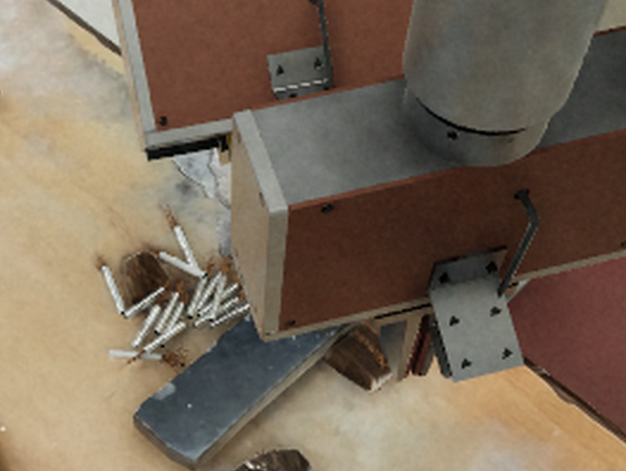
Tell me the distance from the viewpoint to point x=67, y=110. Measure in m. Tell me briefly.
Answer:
In camera coordinates, point x=67, y=110 has a depth of 0.708 m.
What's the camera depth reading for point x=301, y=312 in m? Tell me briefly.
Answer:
The camera sees point x=301, y=312 at a depth of 0.402 m.
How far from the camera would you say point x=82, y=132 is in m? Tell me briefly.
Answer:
Looking through the camera, point x=82, y=132 is about 0.699 m away.
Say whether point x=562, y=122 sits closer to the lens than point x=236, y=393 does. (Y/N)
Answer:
Y
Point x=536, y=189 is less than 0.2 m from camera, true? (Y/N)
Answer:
N
